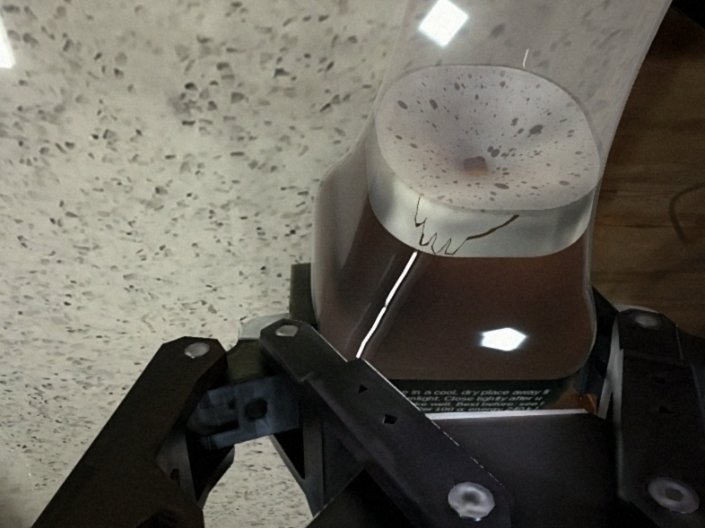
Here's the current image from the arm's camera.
**Question:** Which one is more in the foreground, the point at (189, 67) or the point at (81, 488)? Reply in plain English.
**Answer:** The point at (81, 488).

**Question:** Give me the range from the camera to the point at (20, 126). Answer in centimeters. Reply in plain English.
**Answer:** It's 17.1 centimetres away.

**Question:** The point at (335, 132) — depth? Answer in centimeters. Reply in plain English.
**Answer:** I'd estimate 18.4 centimetres.

**Question:** What's the camera's distance to the point at (689, 466)? Answer in centimeters. Reply in plain English.
**Answer:** I'd estimate 7.8 centimetres.

**Question:** Can you tell me whether the point at (229, 262) or the point at (691, 11) is closer to the camera? Reply in plain English.
**Answer:** The point at (229, 262) is closer.

**Question:** Please give distance of the point at (691, 11) from the point at (229, 262). Answer in centimeters. Reply in plain English.
**Answer:** About 85.4 centimetres, straight-line.

